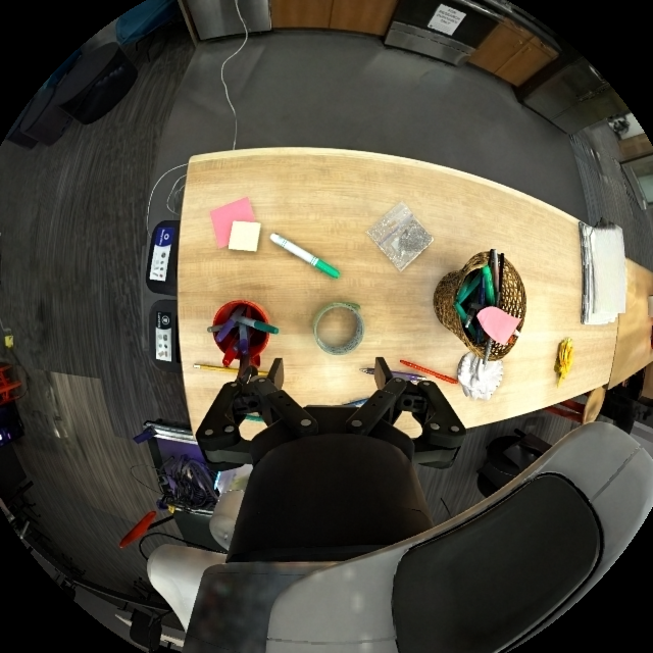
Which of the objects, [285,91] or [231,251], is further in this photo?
[285,91]

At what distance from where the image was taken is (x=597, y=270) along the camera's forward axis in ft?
1.562

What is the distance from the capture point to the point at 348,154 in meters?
0.417

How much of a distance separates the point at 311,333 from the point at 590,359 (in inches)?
38.39

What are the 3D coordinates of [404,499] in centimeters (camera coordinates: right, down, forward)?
(2.4, 5.3, 6.4)

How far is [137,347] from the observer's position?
134.1 centimetres

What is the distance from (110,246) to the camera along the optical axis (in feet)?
4.054

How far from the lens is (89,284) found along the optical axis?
124.4 cm

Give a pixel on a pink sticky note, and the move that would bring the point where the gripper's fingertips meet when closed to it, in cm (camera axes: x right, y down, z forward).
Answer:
[221,225], offset (-19.1, -21.3, 19.2)

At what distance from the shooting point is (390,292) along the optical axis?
1.509 feet

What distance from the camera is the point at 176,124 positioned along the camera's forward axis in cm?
116.7

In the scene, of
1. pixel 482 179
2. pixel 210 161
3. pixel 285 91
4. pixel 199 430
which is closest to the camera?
pixel 199 430

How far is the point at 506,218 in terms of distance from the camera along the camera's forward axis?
46.3cm

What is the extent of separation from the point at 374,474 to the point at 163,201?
5.801 ft

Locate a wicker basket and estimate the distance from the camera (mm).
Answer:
[446,295], 413 mm

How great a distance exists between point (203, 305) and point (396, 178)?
43.9 cm

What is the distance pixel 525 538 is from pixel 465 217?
57.3 centimetres

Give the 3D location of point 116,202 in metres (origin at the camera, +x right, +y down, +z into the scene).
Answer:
(-1.433, -0.847, 1.197)

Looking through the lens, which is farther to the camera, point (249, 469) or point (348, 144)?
point (348, 144)
